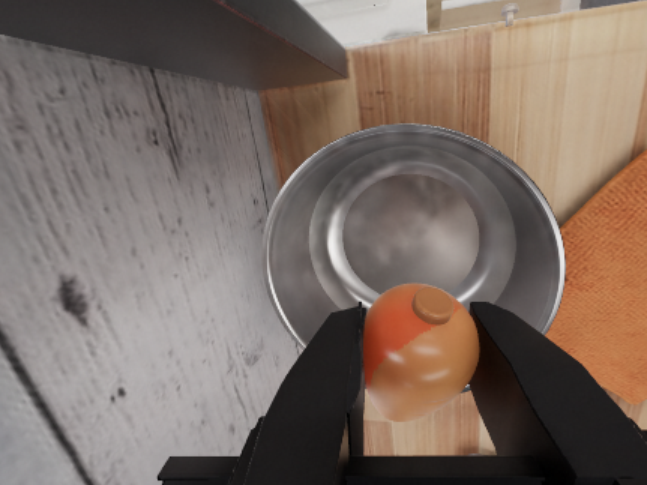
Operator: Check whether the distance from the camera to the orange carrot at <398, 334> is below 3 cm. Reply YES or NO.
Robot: NO.
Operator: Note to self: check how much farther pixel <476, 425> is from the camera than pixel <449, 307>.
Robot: 11.7 cm.
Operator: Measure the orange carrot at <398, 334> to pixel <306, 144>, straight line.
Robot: 11.8 cm.
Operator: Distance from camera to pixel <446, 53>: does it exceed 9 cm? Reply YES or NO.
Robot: YES.
